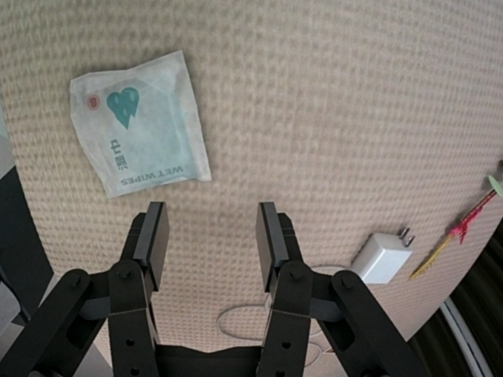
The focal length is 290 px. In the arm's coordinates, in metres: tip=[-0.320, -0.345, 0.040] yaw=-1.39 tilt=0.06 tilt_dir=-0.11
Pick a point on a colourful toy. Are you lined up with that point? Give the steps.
Colourful toy: at (496, 188)
Spot straight below the gripper: (212, 143)
Offset right in the image ≈ 0.322 m
Offset up in the image ≈ -0.034 m
Image right, in the arm's axes = (cos(yaw), sin(yaw)) = (cos(-1.39), sin(-1.39)) = (0.180, -0.984)
Image up, in the arm's axes = (-sin(yaw), cos(yaw)) = (0.984, 0.180)
Move = offset right × image right + offset up × image up = 0.322 × (0.180, -0.984) + (-0.034) × (0.984, 0.180) = (0.025, -0.323) m
New position = tip + move = (-0.320, -0.345) + (0.025, -0.323) = (-0.295, -0.668) m
Length of the move = √(0.025² + (-0.323)²) = 0.324 m
Lined up (within 0.02 m)? 0.324 ≥ 0.02, so no
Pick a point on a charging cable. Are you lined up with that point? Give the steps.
Charging cable: at (223, 313)
Spot straight below the gripper: (212, 143)
Offset right in the image ≈ 0.012 m
Offset up in the image ≈ -0.219 m
Image right, in the arm's axes = (cos(yaw), sin(yaw)) = (cos(-1.39), sin(-1.39)) = (0.180, -0.984)
Image up, in the arm's axes = (-sin(yaw), cos(yaw)) = (0.984, 0.180)
Move = offset right × image right + offset up × image up = 0.012 × (0.180, -0.984) + (-0.219) × (0.984, 0.180) = (-0.213, -0.051) m
New position = tip + move = (-0.320, -0.345) + (-0.213, -0.051) = (-0.533, -0.396) m
Length of the move = √((-0.213)² + (-0.051)²) = 0.219 m
Lined up (within 0.02 m)? 0.219 ≥ 0.02, so no
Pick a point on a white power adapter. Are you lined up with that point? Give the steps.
White power adapter: at (384, 268)
Spot straight below the gripper: (212, 143)
Offset right in the image ≈ 0.179 m
Offset up in the image ≈ -0.124 m
Image right, in the arm's axes = (cos(yaw), sin(yaw)) = (cos(-1.39), sin(-1.39)) = (0.180, -0.984)
Image up, in the arm's axes = (-sin(yaw), cos(yaw)) = (0.984, 0.180)
Move = offset right × image right + offset up × image up = 0.179 × (0.180, -0.984) + (-0.124) × (0.984, 0.180) = (-0.090, -0.198) m
New position = tip + move = (-0.320, -0.345) + (-0.090, -0.198) = (-0.410, -0.543) m
Length of the move = √((-0.090)² + (-0.198)²) = 0.217 m
Lined up (within 0.02 m)? 0.217 ≥ 0.02, so no
